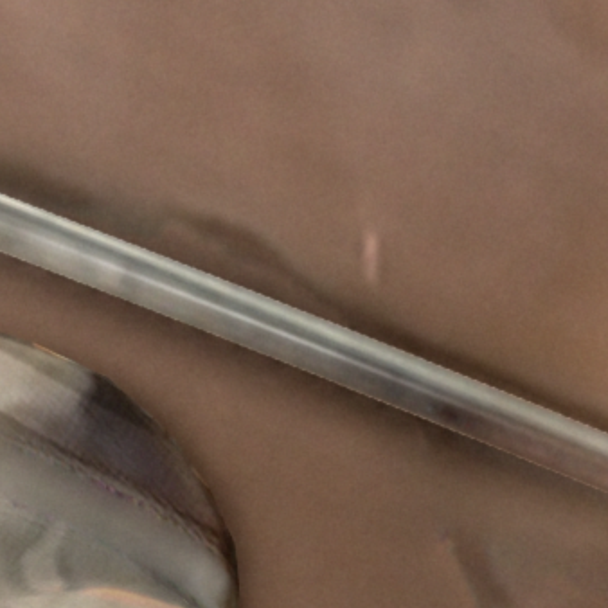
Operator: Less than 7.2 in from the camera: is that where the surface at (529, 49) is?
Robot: yep
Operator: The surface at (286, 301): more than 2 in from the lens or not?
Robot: yep
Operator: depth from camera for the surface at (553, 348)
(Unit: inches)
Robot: roughly 4.3 in
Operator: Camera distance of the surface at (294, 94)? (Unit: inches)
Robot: roughly 4.4 in
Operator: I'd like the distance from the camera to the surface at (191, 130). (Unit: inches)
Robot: roughly 4.4 in
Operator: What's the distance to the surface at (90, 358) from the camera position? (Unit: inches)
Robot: roughly 4.2 in
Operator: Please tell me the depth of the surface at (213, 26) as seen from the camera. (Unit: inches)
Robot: roughly 4.4 in
